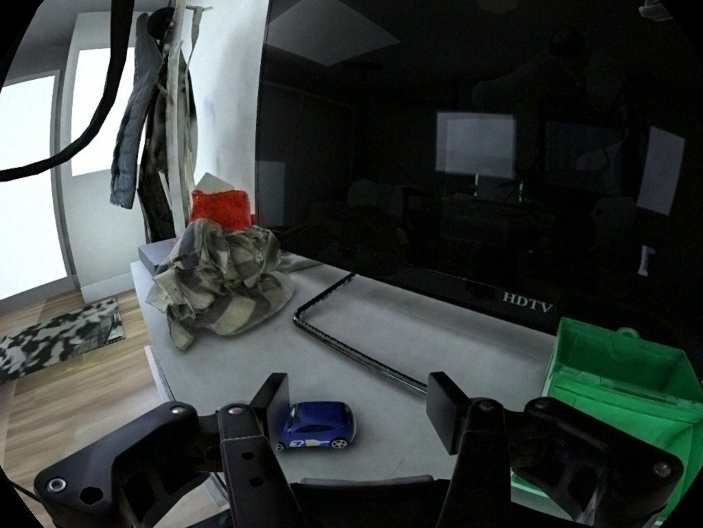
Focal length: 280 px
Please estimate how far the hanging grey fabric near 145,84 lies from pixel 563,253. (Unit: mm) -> They're about 1090 millimetres apart.
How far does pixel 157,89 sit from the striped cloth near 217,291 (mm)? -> It comes to 752 millimetres.
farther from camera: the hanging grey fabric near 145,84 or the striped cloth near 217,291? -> The hanging grey fabric is further.
